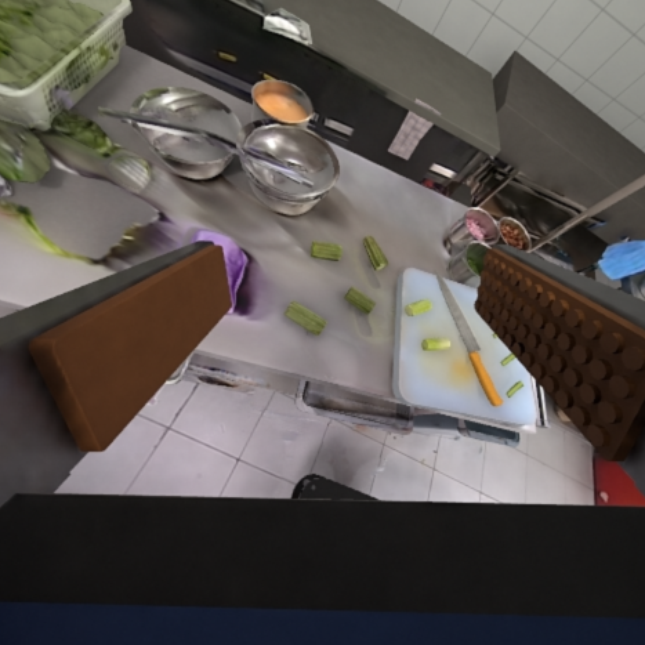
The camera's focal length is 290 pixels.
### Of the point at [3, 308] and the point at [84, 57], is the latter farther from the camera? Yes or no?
No.

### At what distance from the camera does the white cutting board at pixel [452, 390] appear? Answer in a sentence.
The white cutting board at pixel [452, 390] sits about 65.7cm away.

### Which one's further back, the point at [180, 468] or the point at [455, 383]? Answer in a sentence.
The point at [180, 468] lies farther out.

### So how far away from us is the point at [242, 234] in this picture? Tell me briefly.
Around 66.3cm.

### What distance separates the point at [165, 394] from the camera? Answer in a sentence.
It's about 129.8cm away.

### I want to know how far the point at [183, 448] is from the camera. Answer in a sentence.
The point at [183, 448] sits about 126.2cm away.

